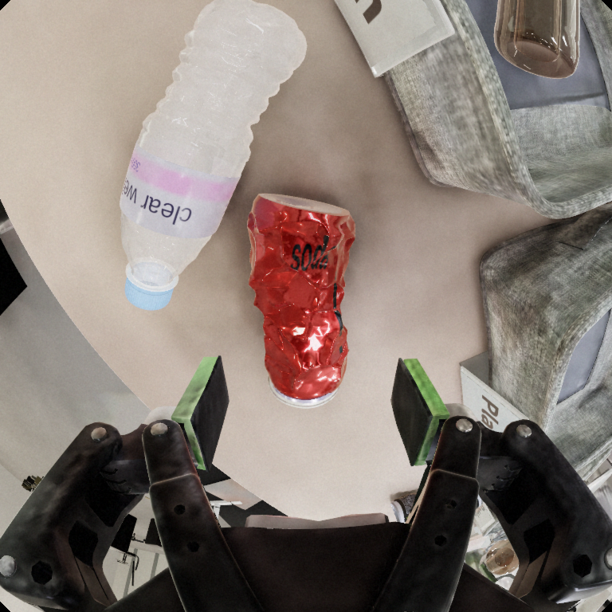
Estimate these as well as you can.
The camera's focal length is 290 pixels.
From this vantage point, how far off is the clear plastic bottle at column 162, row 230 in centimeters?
11.7 cm
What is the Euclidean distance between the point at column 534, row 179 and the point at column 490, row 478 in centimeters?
14.4 cm
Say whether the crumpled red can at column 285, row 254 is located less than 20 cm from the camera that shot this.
yes
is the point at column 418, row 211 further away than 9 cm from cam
yes
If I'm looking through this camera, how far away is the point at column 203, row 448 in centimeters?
8.0 cm
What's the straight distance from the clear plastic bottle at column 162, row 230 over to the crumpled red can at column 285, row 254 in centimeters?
5.7 cm
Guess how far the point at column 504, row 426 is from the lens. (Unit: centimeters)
18.7 cm
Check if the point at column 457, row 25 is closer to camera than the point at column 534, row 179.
yes
